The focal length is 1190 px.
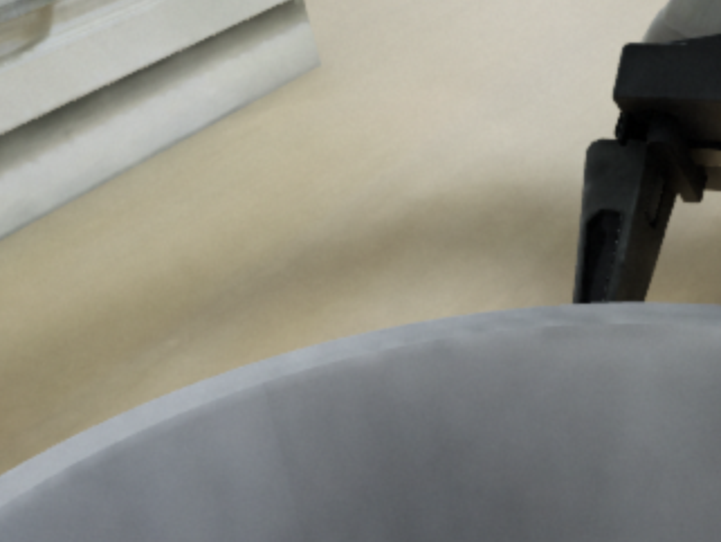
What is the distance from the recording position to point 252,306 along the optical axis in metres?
0.802

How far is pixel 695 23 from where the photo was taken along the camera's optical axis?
0.443m

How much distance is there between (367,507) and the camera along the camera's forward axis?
231mm

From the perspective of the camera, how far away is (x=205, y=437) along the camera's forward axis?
0.706 feet

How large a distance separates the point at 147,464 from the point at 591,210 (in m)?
0.128

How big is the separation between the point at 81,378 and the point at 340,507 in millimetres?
548

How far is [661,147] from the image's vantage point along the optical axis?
279 mm

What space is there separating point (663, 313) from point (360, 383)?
0.057 meters

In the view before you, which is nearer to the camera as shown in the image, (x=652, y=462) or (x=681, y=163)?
(x=652, y=462)

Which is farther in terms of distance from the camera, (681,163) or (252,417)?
(681,163)

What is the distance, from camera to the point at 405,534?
235 mm

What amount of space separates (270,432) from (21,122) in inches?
31.83

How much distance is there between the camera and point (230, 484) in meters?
0.220

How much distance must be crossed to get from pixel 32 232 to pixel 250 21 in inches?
13.88

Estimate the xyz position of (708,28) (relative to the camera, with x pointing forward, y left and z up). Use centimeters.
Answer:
(43.4, -12.8, 8.9)

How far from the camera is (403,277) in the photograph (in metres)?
0.804

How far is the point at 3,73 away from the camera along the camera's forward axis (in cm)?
95.7

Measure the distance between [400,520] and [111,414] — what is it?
19.53 inches

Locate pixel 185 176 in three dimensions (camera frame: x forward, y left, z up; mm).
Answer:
(1059, 153, 82)

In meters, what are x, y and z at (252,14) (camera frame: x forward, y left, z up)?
(1.188, 0.104, 0.250)
